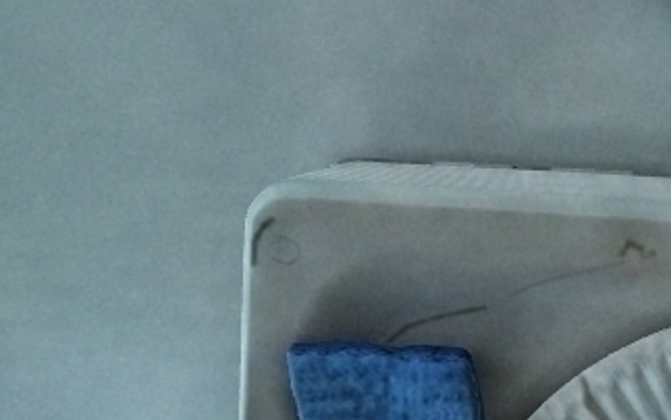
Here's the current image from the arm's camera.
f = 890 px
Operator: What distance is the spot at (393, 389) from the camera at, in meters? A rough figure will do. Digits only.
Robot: 0.29
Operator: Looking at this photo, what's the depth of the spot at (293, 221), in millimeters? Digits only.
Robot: 309
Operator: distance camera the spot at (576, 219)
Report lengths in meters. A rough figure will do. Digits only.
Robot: 0.29
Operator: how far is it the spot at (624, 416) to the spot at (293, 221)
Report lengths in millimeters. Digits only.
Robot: 129
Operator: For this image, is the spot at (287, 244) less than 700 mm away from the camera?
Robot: Yep
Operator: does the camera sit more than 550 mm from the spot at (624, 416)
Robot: Nope
